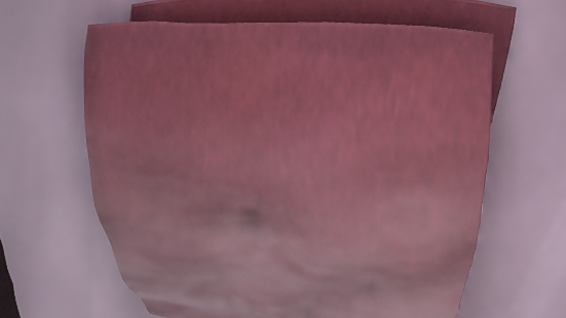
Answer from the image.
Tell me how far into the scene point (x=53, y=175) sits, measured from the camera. 15.3 centimetres
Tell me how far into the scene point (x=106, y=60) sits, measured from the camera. 12.7 centimetres
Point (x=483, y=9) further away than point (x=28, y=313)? no
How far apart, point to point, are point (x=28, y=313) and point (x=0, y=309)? 4.5 centimetres
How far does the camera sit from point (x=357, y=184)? 12.7 centimetres
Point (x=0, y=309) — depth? 13.2 centimetres
